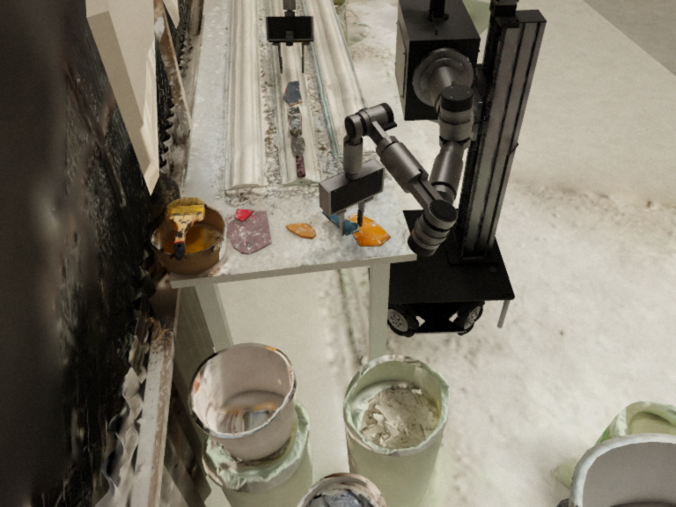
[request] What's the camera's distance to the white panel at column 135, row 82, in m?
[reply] 1.05m
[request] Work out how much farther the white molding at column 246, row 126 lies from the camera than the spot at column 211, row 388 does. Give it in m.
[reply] 0.29m
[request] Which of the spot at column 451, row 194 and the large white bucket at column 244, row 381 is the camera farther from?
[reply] The large white bucket at column 244, row 381
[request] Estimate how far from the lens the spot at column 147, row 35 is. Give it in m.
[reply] 1.19m
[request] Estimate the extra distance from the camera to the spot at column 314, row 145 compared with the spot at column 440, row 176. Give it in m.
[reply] 0.57m
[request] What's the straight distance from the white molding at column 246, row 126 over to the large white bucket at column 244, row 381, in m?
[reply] 0.82m
